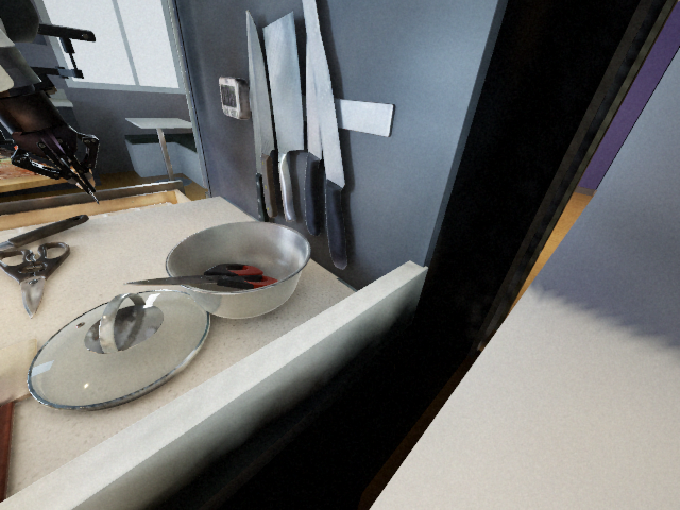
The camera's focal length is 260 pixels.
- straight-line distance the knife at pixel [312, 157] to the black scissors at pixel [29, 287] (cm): 46.1
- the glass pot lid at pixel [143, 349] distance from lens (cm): 29.0
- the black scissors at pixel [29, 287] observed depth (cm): 38.9
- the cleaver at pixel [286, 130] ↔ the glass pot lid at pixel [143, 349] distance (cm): 35.9
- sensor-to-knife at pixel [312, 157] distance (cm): 40.0
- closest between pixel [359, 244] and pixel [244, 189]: pixel [359, 244]
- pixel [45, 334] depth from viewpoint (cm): 32.9
